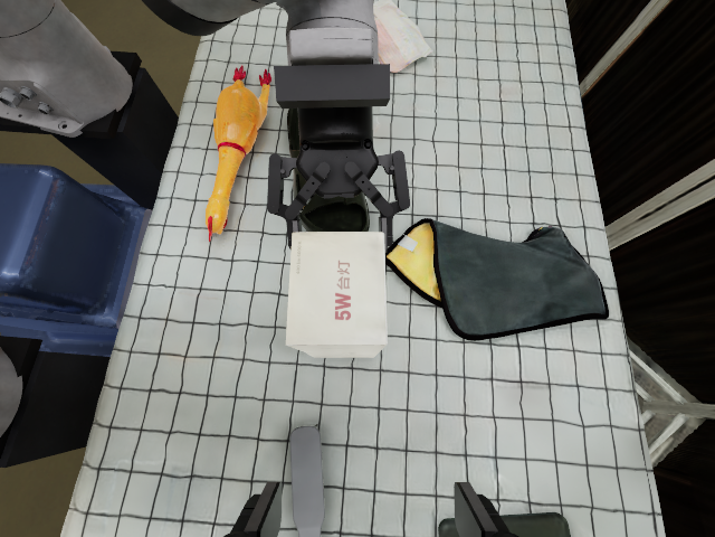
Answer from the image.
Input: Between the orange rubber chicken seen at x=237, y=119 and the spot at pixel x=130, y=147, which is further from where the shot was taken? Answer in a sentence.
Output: Ranking the spot at pixel x=130, y=147 and the orange rubber chicken seen at x=237, y=119 by depth, the farther comes out as the spot at pixel x=130, y=147.
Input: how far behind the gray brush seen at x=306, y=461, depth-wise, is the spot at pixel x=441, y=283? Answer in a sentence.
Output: From the camera, the spot at pixel x=441, y=283 is more distant than the gray brush seen at x=306, y=461 by 3.1 inches.
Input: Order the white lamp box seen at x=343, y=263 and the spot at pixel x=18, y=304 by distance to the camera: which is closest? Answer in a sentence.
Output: In the depth comparison of the white lamp box seen at x=343, y=263 and the spot at pixel x=18, y=304, the closer one is the white lamp box seen at x=343, y=263.
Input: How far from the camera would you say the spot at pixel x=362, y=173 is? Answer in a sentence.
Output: The camera sees the spot at pixel x=362, y=173 at a depth of 13.4 inches.
